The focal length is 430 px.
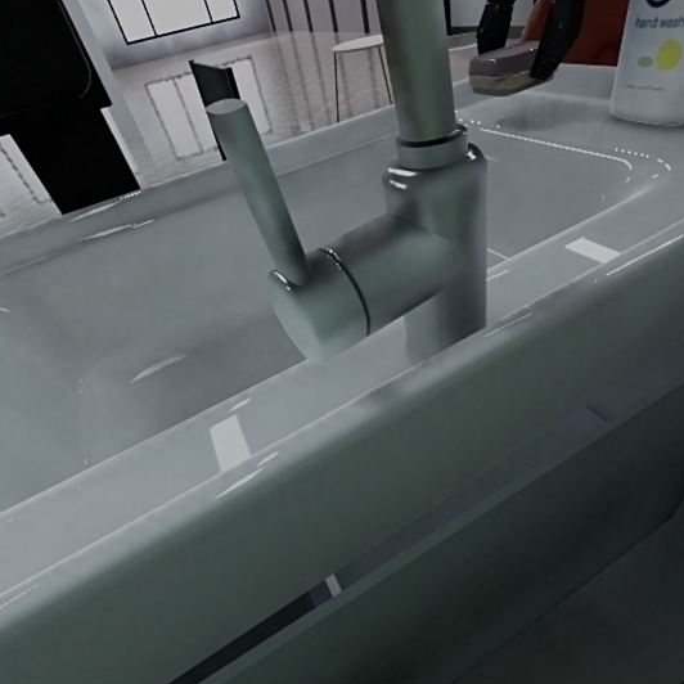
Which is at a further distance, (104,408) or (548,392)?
(104,408)

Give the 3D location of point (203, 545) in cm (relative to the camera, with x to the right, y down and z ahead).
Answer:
(-4.4, 6.6, 14.0)

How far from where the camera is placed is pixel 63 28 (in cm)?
58.2

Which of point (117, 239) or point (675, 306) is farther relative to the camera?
point (117, 239)

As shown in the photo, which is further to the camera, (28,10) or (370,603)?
(28,10)

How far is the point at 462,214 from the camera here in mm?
172

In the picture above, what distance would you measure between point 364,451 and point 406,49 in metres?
0.14

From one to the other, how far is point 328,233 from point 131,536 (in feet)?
1.58

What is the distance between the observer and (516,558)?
29.3cm

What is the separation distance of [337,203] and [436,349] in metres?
0.40

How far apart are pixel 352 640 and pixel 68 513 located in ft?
0.53

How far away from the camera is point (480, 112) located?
1.919 feet

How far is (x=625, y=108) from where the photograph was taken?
0.45 m

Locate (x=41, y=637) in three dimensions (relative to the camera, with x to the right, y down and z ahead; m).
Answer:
(-0.087, 0.085, 0.127)

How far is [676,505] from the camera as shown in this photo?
0.46m

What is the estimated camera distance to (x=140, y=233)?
50.1 centimetres

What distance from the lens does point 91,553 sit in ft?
0.44
